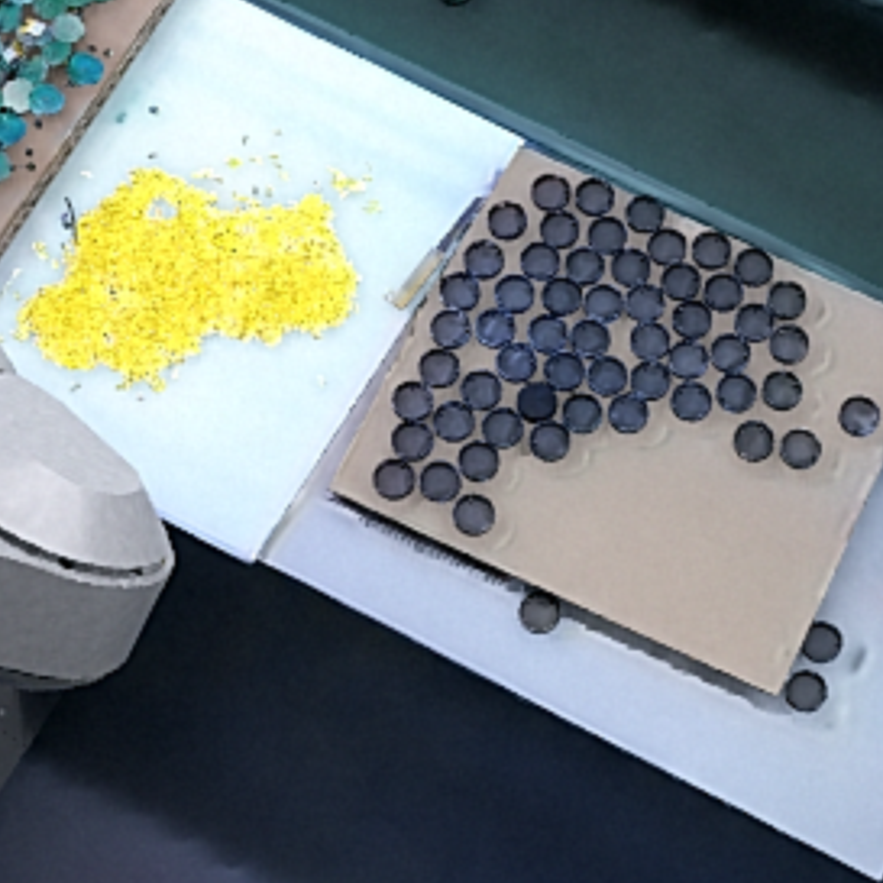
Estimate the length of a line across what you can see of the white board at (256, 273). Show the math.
Physical size ≈ 29.2 cm
Opposite edges: (71, 153), (384, 356)
Apparent size = √((384 − 71)² + (356 − 153)²) = 373 px
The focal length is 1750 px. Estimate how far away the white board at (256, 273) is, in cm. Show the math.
Distance = focal length × physical size ÷ apparent size = 1750 × 29.2 ÷ 373 = 137.0 cm
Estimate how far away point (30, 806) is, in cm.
188.2
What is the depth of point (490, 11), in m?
1.403
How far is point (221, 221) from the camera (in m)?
1.318
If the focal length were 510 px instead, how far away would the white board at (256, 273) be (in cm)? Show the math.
Distance = focal length × physical size ÷ apparent size = 510 × 29.2 ÷ 373 = 39.9 cm
